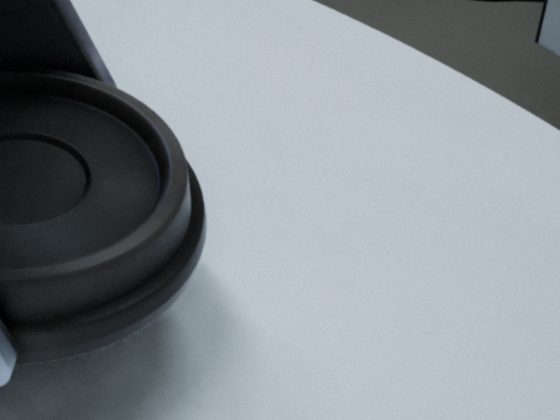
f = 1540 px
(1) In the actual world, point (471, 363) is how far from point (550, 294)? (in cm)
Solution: roughly 3.3 centimeters
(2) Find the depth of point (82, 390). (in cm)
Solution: roughly 32.9 centimeters
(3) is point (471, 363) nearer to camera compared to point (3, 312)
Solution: no
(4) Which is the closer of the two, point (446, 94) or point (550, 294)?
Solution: point (550, 294)
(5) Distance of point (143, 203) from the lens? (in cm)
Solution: roughly 31.9 centimeters
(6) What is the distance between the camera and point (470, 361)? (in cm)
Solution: roughly 34.7 centimeters
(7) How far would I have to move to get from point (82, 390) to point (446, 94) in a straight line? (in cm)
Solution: roughly 15.2 centimeters
